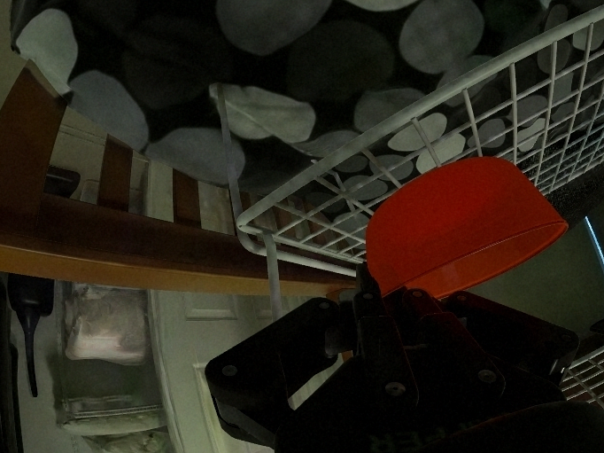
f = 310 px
Tell me the distance from the viewpoint to the surface at (42, 92). [mm]
227
Give me the depth of the orange-red bowl located at (473, 211). [mm]
105
From this vantage point, how far off is the white wire rack located at (583, 21) in mm?
73
closer to camera: the surface at (541, 335) or the surface at (106, 265)?
surface at (541, 335)
